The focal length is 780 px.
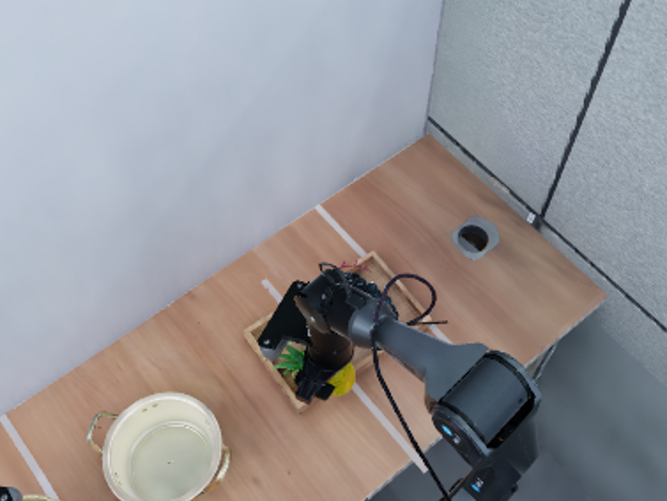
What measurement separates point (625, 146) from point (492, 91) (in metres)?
0.255

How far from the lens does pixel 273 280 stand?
1.309 m

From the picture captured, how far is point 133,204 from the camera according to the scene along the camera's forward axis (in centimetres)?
103.7

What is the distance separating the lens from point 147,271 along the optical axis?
3.857ft

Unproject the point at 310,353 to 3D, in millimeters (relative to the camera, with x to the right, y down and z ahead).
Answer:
(-31, 139, 1054)

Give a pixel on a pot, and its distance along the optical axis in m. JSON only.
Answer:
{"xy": [144, 462], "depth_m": 1.155}

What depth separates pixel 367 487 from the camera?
1135 millimetres

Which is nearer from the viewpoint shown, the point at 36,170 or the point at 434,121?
the point at 36,170

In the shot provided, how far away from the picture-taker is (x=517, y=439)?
76.3cm

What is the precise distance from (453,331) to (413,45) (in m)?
0.464

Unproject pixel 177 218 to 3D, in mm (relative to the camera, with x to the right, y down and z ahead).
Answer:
(-226, -46, 1130)

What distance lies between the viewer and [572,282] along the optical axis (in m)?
1.302

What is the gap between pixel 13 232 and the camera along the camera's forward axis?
924 mm

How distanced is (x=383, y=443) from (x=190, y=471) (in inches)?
11.31

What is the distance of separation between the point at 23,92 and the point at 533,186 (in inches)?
32.26

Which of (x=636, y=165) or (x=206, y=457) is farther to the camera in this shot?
(x=206, y=457)

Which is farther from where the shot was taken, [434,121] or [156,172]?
[434,121]

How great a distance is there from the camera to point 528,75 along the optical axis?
3.724 ft
